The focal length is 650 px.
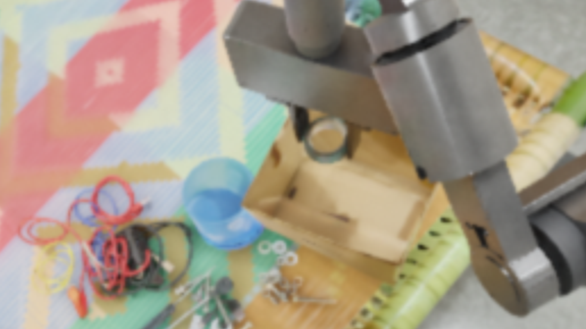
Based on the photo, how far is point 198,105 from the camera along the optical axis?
0.95 metres

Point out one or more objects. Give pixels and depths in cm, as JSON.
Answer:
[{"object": "blue plastic tub", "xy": [210, 191], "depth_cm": 80.2}]

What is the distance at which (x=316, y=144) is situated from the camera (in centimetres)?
86.1

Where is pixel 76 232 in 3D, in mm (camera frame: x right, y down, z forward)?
(-311, 96, 881)

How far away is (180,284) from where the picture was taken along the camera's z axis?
0.83 metres

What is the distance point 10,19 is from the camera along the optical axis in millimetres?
1073

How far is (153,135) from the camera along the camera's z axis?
939 millimetres

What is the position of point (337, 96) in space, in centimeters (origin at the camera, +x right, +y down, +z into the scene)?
(3.5, -5.8, 59.8)

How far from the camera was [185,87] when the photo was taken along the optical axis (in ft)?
3.18

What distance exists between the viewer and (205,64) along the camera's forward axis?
984 mm

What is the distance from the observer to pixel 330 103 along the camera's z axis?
61.4cm
